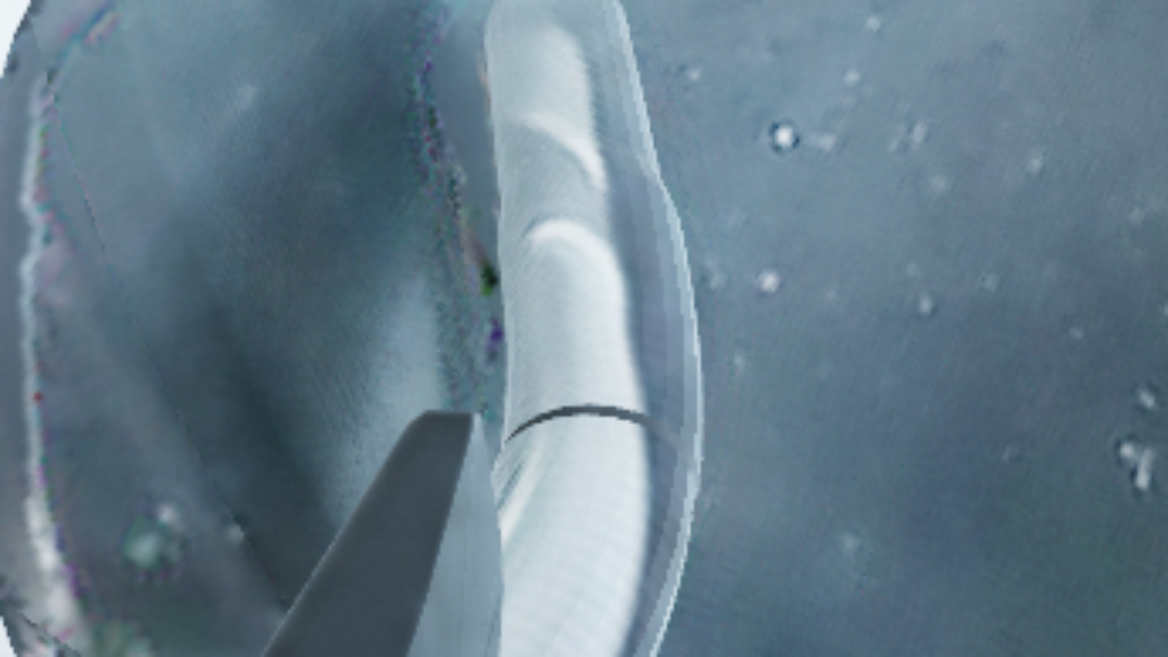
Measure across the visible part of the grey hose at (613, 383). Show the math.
Real size ≈ 2.4 cm
Opposite edges: (508, 384), (700, 383)
Apparent size = √((700 - 508)² + (384 - 383)²) = 192 px
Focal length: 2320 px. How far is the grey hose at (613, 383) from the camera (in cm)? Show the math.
Depth = focal length × real size / apparent size = 2320 × 2.4 / 192 = 29.0 cm
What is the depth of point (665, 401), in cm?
29.0
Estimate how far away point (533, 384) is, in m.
0.292
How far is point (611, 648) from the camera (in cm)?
26.0
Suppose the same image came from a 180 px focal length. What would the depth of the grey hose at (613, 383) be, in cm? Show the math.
Depth = focal length × real size / apparent size = 180 × 2.4 / 192 = 2.2 cm
